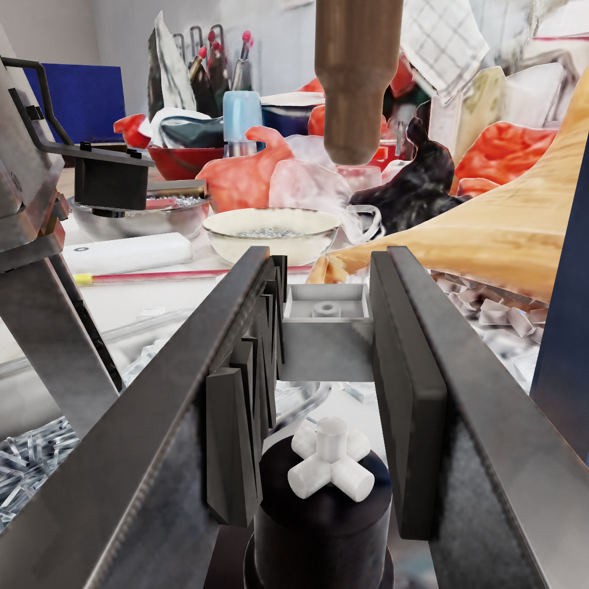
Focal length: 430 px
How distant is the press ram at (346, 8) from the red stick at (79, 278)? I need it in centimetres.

46.2cm

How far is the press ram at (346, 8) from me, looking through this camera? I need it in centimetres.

6.5cm

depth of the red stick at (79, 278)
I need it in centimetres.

46.1cm

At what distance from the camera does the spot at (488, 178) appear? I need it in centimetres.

70.7cm

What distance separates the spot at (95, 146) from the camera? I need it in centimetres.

166.8cm

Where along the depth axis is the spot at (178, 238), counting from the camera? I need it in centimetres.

55.2cm

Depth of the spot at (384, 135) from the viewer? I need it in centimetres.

84.3cm

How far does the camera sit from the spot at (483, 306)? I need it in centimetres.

31.0cm

